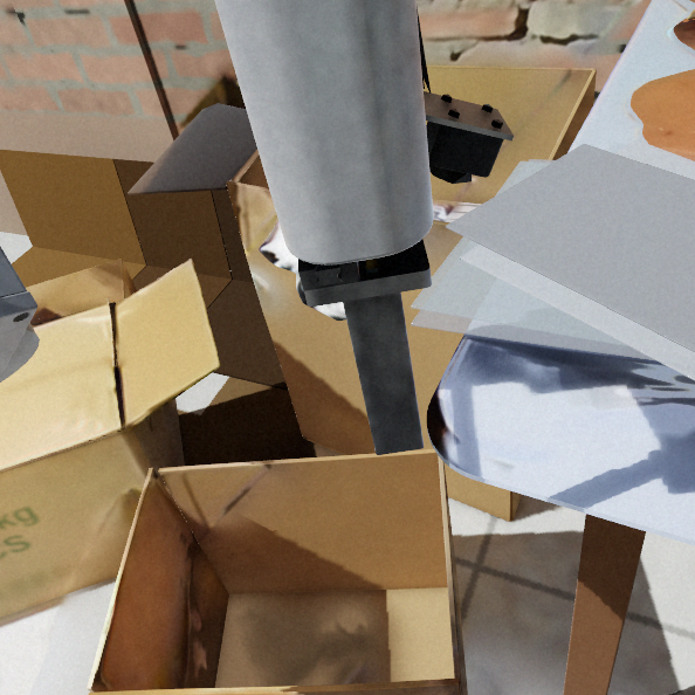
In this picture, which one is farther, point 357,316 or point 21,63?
point 21,63

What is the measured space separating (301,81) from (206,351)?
85.0cm

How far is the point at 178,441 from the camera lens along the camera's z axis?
1.32 m

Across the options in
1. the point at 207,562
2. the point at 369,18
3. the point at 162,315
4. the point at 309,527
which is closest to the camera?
the point at 369,18

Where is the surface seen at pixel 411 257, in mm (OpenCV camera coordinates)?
(19, -27, 204)

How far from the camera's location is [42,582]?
43.81 inches

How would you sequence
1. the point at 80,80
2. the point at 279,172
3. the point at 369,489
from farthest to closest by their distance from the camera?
the point at 80,80 → the point at 369,489 → the point at 279,172

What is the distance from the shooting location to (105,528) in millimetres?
1077

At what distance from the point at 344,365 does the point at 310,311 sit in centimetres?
10.9

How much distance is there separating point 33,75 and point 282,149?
171.3 cm

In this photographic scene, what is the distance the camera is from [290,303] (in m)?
1.03

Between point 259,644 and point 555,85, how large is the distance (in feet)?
3.19

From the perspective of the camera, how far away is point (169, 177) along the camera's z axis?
1180 mm

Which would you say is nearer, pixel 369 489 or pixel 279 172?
pixel 279 172

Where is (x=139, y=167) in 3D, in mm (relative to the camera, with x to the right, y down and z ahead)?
(-503, -435, 1645)

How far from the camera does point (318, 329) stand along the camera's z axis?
1.04 m

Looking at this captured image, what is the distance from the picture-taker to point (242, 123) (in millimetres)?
1218

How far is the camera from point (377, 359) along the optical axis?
0.795 ft

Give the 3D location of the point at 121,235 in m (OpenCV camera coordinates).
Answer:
(-0.606, -0.299, 1.819)

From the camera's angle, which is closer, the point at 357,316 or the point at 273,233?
the point at 357,316

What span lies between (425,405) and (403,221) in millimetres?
861

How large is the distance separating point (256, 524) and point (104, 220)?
1158 mm

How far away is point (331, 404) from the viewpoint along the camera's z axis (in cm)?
117.3
